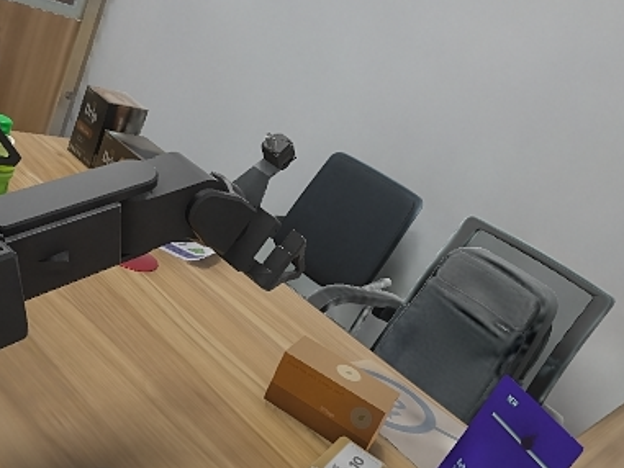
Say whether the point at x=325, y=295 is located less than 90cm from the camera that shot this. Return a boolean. False
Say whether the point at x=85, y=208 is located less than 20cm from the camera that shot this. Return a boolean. False
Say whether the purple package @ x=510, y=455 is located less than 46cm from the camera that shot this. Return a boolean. False
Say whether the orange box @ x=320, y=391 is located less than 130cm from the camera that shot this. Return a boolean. True
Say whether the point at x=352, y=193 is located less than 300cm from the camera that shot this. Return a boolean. True
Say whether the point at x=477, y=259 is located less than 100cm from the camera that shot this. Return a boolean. False
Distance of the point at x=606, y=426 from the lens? Somewhere near 135.0cm.
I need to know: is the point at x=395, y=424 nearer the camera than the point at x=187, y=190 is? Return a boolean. False
